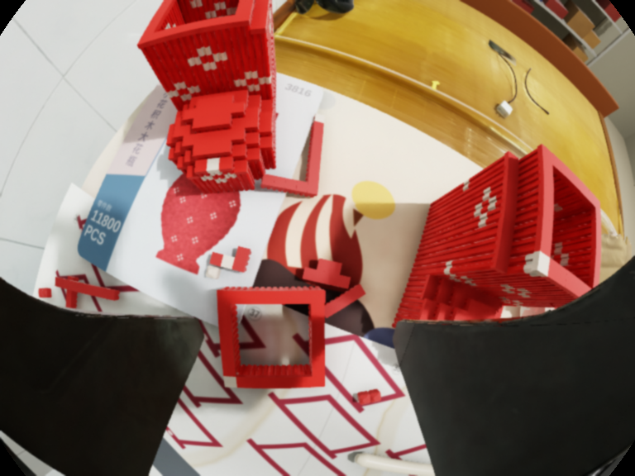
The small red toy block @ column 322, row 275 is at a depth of fifteen centimetres.
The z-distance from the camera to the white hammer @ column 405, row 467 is twelve centimetres.
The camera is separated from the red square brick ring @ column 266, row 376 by twelve centimetres.
